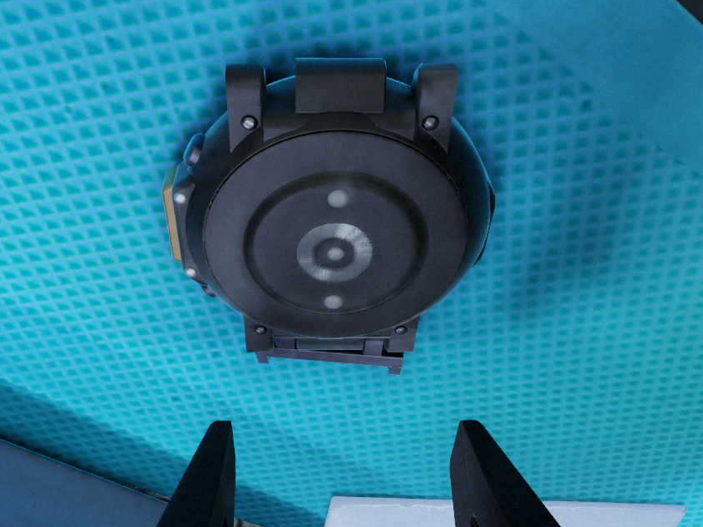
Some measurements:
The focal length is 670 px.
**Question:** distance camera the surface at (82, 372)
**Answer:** 134 millimeters

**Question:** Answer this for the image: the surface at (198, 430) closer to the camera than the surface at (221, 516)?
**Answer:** nope

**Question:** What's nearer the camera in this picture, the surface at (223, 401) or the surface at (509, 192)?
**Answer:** the surface at (509, 192)

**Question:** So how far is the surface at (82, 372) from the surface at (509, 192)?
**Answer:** 91 millimeters

